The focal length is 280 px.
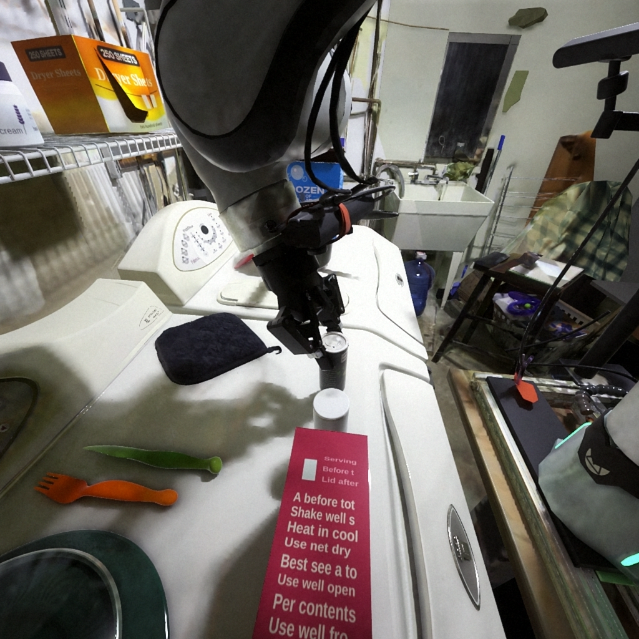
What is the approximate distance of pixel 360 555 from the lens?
0.184m

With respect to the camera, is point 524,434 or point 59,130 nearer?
point 524,434

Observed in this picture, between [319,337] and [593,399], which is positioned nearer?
[319,337]

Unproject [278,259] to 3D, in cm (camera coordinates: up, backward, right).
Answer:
(6.6, -30.9, -4.5)

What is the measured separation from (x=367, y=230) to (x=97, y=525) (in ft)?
3.521

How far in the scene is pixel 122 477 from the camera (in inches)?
13.20

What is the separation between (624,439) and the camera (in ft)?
1.033

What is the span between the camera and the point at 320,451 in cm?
23.9

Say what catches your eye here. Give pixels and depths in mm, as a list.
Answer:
- pink sugar box [322,556]: 182 mm
- black pot holder [199,347]: 495 mm
- stool [496,256]: 1447 mm
- white appliance [416,434]: 436 mm

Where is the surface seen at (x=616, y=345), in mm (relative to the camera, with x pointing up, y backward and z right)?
(-51, -552, 584)

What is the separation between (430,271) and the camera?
2037 millimetres

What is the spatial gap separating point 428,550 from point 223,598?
0.695 ft

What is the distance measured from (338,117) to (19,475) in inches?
20.38

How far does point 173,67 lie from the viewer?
157mm

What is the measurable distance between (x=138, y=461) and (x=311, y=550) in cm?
27.7

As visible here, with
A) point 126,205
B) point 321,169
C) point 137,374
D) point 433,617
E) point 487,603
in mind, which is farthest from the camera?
point 126,205

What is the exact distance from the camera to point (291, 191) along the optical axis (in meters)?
0.301

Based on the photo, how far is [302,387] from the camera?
45.4cm
